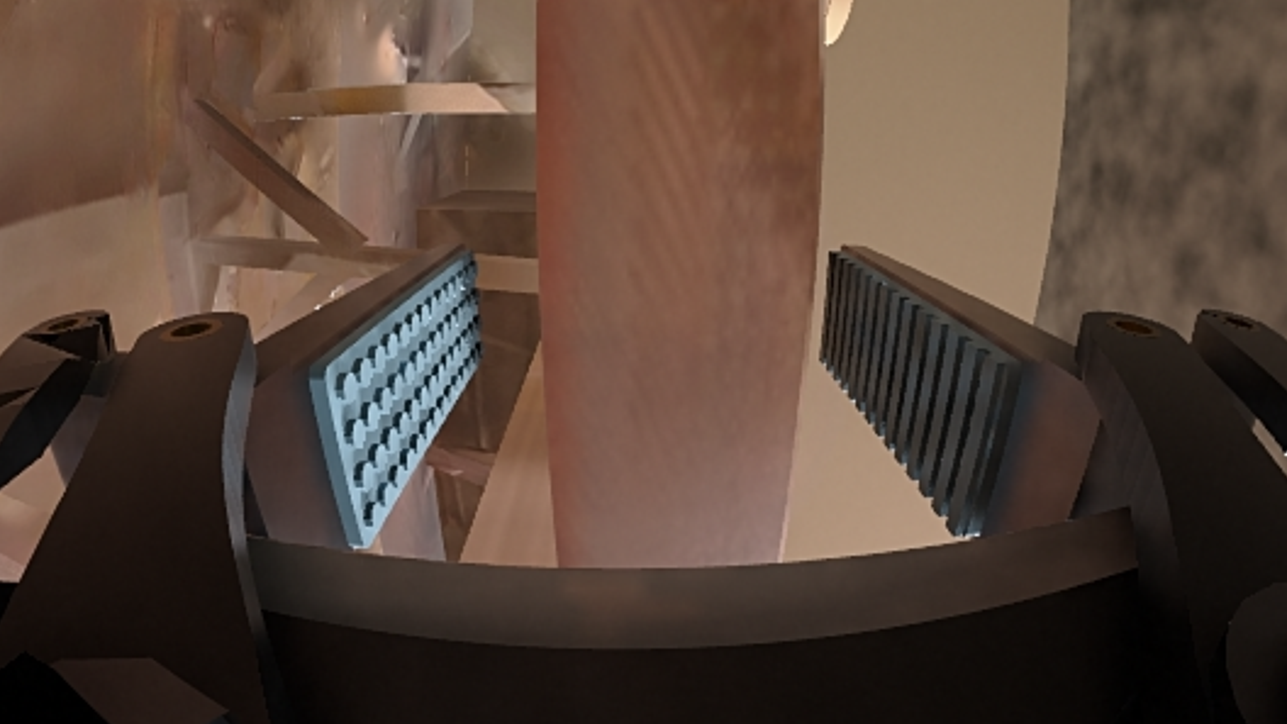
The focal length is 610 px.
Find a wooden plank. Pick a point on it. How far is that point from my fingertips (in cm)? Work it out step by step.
Where the fingertips would meet: pixel (653, 299), depth ~ 11.8 cm
Wooden plank: pixel (681, 162), depth ~ 9.1 cm
Ahead = object depth - fingertip depth = 9.1 - 11.8 = -2.7 cm
Right of the fingertips ~ 0.4 cm
Down from the fingertips ~ -2.1 cm
Straight-line distance = sqrt(ahead**2 + right**2 + down**2) = sqrt((-2.7)**2 + 0.4**2 + (-2.1)**2) = 3.4 cm
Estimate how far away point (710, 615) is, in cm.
2.4
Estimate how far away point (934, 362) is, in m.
0.068
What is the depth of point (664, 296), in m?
0.096
